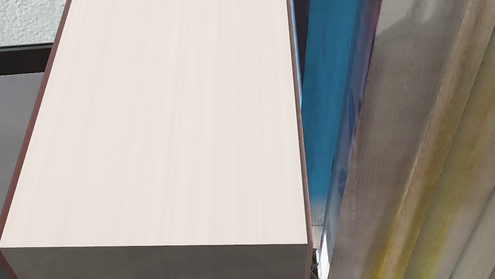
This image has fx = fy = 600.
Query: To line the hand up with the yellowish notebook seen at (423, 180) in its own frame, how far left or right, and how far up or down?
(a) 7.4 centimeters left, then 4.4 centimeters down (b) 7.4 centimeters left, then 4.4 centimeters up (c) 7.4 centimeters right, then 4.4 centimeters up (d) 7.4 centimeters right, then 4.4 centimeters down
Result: (d)
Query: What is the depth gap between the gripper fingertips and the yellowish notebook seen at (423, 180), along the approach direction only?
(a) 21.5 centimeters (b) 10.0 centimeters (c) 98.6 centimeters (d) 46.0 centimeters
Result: (b)
